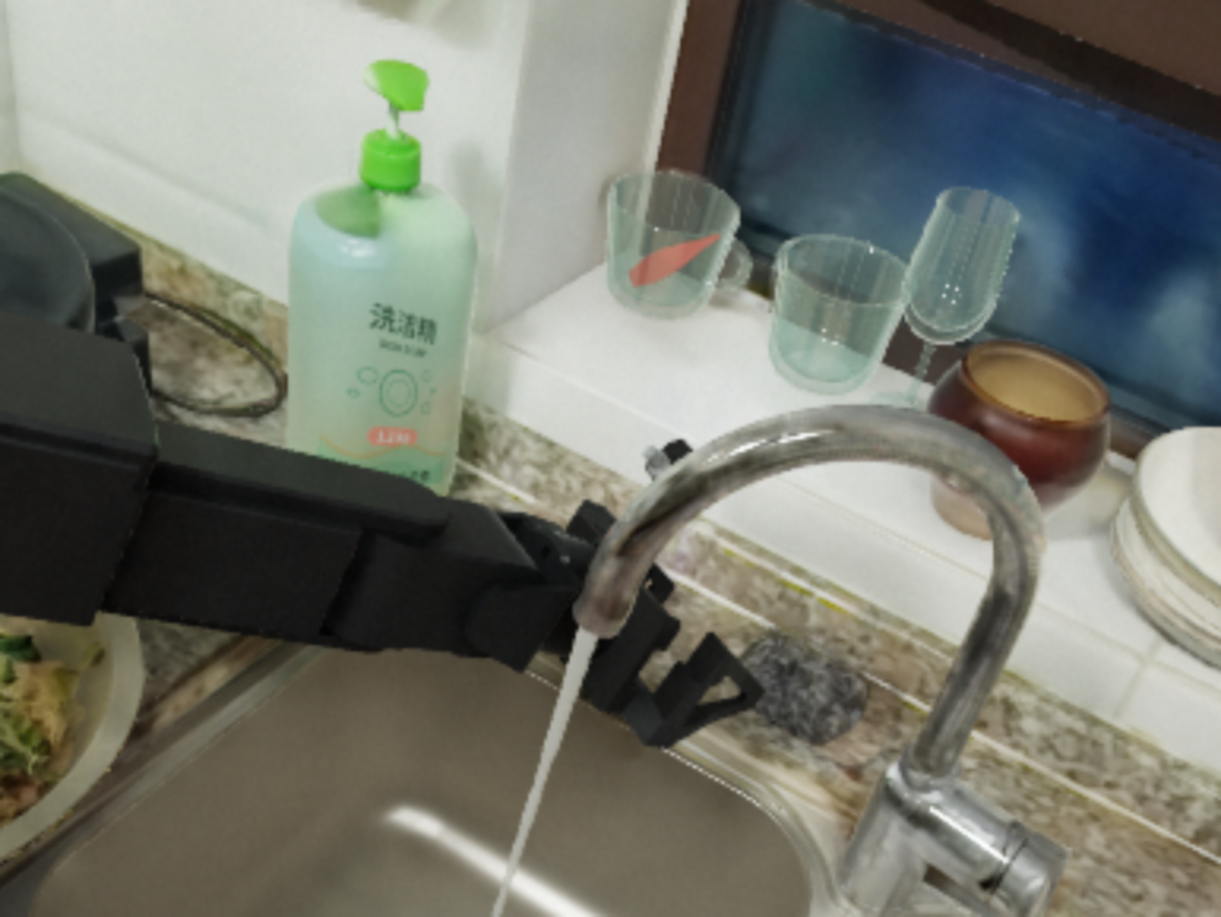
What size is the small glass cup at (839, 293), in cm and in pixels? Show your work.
Real span ~ 11.4 cm
Opposite edges: (827, 394), (846, 237)
Apparent span = sqrt((846 - 827)**2 + (394 - 237)**2) = 158 px
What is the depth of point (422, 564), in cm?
67.7
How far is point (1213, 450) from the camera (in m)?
0.916
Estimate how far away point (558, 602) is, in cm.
72.3
